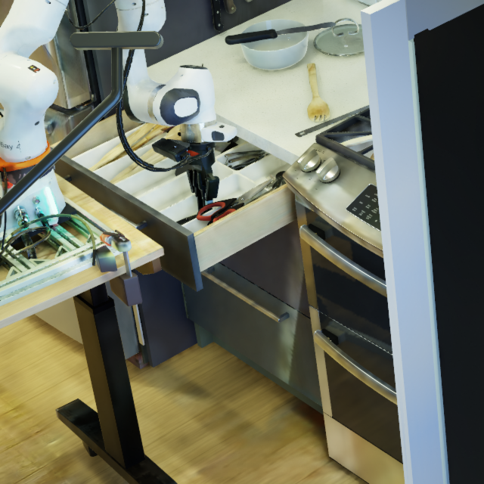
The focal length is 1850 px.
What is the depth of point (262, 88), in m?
4.654
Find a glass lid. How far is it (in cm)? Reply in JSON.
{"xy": [335, 35], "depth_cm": 479.0}
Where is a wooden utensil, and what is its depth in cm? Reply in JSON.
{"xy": [319, 110], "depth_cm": 451.6}
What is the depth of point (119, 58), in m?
3.498
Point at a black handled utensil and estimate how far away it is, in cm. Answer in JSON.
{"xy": [252, 35], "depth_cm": 472.0}
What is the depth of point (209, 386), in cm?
515.9
